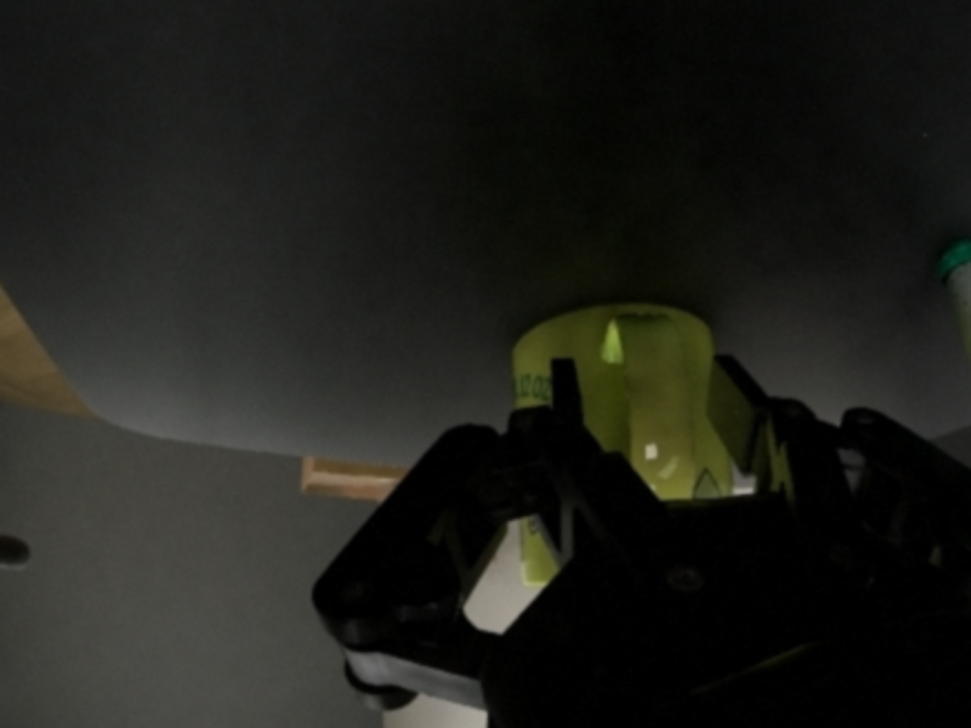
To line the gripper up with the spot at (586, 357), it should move 1.5 cm left and 0.2 cm up.
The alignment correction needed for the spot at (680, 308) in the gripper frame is 2.2 cm right and 1.5 cm up.
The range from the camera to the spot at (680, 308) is 19.6 cm.
